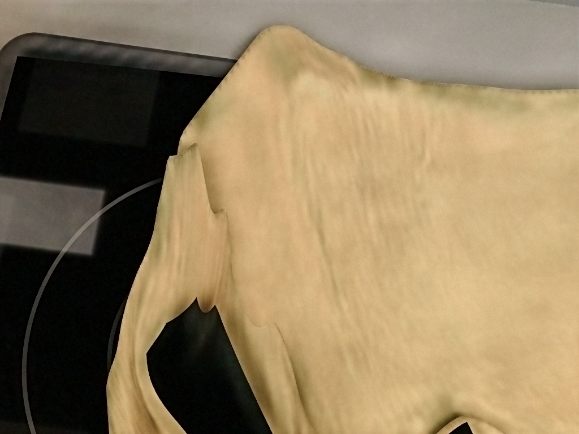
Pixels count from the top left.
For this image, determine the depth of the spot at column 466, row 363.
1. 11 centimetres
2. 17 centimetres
2.

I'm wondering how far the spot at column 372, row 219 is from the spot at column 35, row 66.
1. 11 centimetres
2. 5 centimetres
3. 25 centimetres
1.

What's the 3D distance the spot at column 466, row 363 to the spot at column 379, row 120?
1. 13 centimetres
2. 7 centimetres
2.

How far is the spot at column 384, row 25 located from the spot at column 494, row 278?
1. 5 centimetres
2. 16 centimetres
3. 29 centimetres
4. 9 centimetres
4.

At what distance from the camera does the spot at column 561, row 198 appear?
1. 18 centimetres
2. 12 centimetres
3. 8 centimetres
1.

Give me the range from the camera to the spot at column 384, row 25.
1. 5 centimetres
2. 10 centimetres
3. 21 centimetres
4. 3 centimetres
3.

